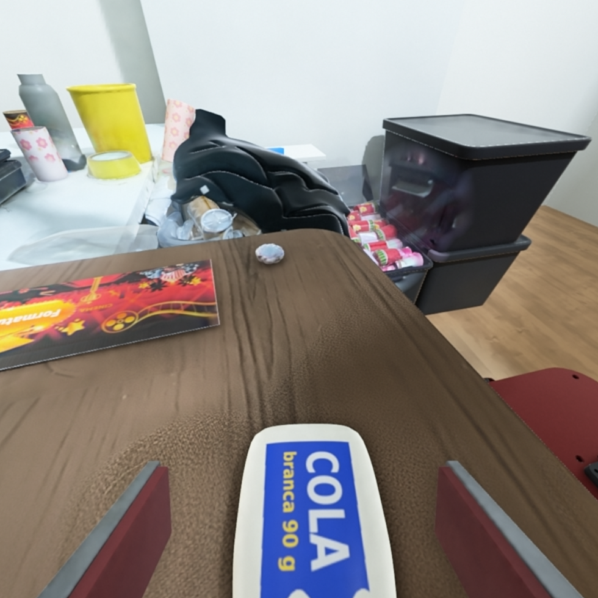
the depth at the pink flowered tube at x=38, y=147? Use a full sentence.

The depth of the pink flowered tube at x=38, y=147 is 23.1 in.

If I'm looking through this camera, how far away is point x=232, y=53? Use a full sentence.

The camera is separated from point x=232, y=53 by 39.8 in.

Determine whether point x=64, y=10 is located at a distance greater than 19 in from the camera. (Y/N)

Y

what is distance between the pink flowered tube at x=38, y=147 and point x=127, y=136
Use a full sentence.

The distance of the pink flowered tube at x=38, y=147 from point x=127, y=136 is about 7.1 in.

